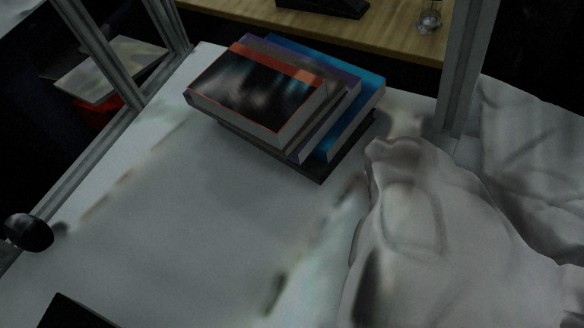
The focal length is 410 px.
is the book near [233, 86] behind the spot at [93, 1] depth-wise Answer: No.
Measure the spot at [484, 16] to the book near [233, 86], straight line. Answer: 36.9 cm.
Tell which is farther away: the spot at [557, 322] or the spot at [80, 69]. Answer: The spot at [80, 69].
